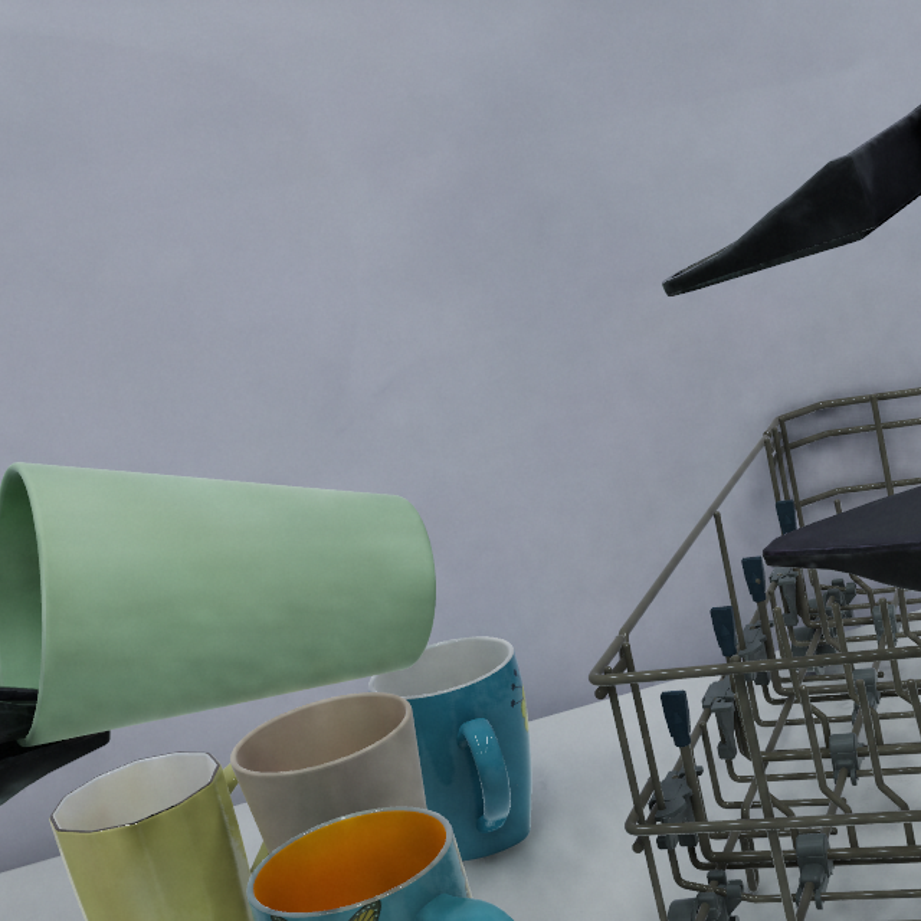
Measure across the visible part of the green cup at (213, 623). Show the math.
Physical size ≈ 7.3 cm
Edges: (213, 479), (213, 709)
Size in the image = 709 - 479 = 230 px
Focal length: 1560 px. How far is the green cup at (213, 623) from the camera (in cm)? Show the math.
Distance = focal length · physical size / size in the image = 1560 · 7.3 / 230 = 49.5 cm
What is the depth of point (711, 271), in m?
0.473
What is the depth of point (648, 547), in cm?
104.2
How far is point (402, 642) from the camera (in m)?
0.518
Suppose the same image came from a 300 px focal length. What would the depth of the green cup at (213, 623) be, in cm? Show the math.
Distance = focal length · physical size / size in the image = 300 · 7.3 / 230 = 9.5 cm
